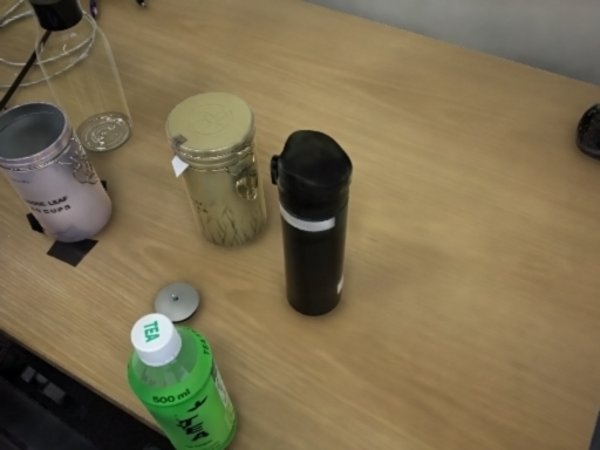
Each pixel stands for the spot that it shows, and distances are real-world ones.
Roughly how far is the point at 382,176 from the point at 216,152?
274 millimetres

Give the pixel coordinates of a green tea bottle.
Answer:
(205, 404)

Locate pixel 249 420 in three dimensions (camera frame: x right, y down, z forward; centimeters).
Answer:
(-5.1, 19.5, 56.5)

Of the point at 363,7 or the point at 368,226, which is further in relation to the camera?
the point at 363,7

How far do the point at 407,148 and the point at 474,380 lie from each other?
13.28 inches

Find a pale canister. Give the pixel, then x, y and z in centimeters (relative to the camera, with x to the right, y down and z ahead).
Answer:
(27,138), at (-32.2, -10.2, 66.8)

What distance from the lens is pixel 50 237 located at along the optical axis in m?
0.714

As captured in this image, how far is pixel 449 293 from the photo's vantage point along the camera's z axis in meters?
0.643

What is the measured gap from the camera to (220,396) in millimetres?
482

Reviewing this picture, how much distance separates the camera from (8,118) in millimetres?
636

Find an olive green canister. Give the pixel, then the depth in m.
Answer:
(239, 212), 0.648 m

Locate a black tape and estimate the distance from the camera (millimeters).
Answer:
[72,256], 698 millimeters

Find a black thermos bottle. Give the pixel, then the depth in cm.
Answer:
(319, 238), 51.4 cm

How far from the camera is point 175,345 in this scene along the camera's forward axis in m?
0.405

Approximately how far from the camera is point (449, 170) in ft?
2.482

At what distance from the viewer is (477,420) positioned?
556 mm

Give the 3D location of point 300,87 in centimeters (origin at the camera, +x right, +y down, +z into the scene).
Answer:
(0.1, -21.3, 87.5)

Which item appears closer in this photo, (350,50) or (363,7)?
(350,50)

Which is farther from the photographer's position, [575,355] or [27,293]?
[27,293]

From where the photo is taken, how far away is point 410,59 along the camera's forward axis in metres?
0.905

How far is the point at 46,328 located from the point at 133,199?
19.8 centimetres

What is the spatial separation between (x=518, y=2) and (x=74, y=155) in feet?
2.420
